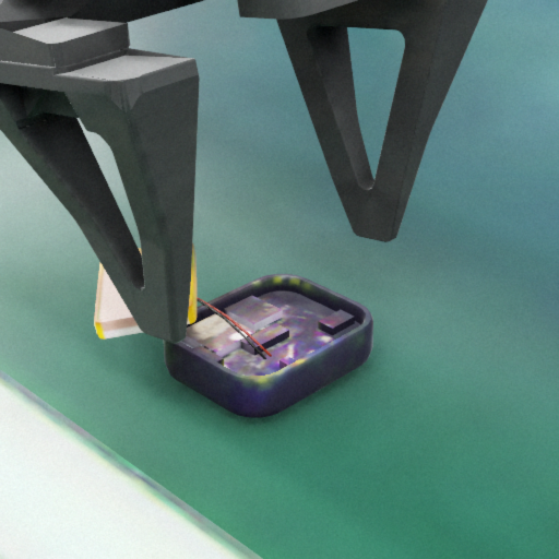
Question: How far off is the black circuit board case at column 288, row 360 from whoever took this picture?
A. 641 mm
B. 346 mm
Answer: B. 346 mm

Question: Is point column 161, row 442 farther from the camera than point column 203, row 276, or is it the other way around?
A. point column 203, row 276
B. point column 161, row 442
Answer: A. point column 203, row 276

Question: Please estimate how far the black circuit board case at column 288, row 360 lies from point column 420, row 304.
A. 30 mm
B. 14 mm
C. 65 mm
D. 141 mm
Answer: C. 65 mm

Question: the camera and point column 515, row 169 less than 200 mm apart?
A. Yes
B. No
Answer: B. No

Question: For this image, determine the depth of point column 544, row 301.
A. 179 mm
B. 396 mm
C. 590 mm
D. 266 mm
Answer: B. 396 mm

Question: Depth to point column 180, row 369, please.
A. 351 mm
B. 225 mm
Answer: A. 351 mm

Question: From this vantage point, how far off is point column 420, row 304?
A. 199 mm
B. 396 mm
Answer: B. 396 mm

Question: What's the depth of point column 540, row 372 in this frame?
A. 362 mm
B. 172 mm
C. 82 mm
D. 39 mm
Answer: A. 362 mm

